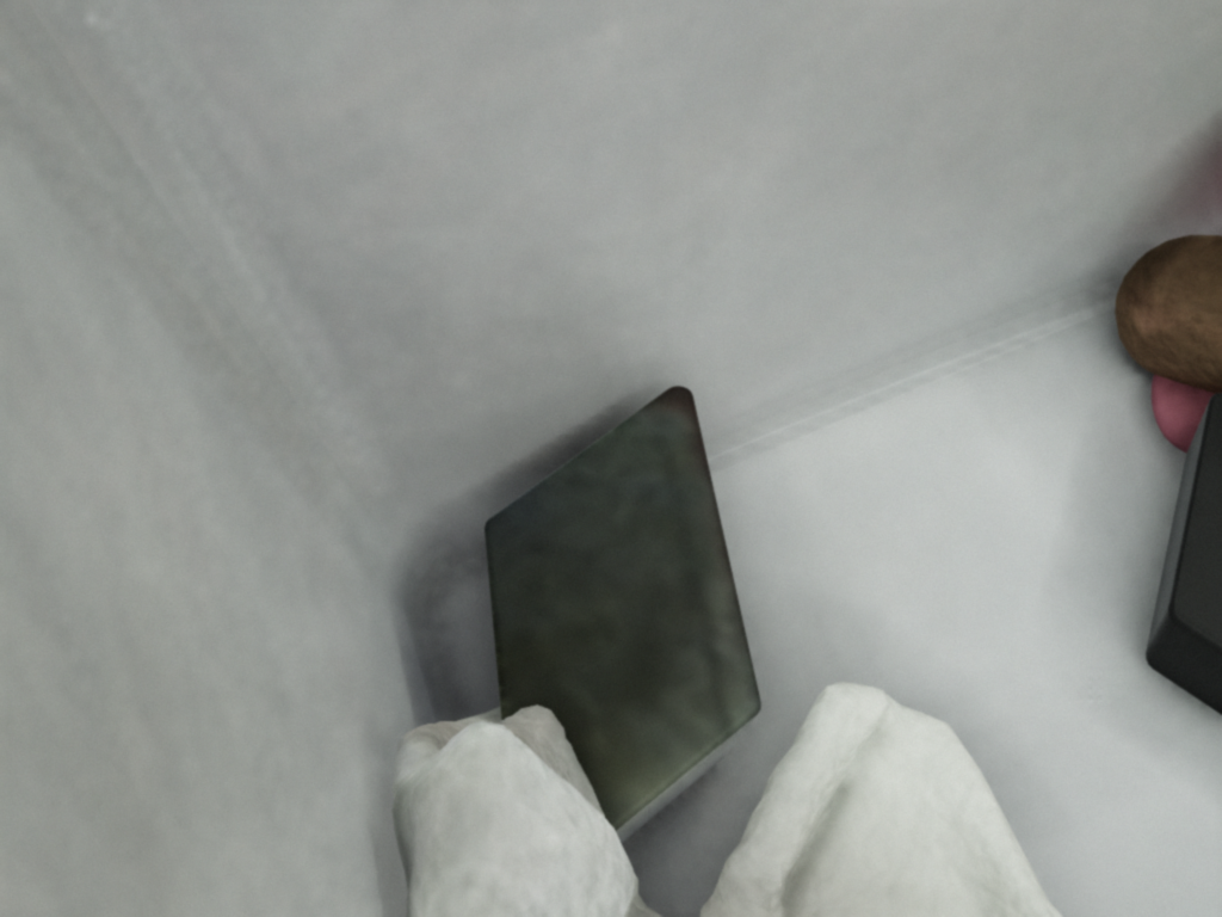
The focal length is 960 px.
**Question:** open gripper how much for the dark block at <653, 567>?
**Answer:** Around 3.4 cm

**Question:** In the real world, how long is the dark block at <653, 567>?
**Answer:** Around 5.3 cm

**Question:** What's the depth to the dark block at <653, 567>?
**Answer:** Around 13.8 cm

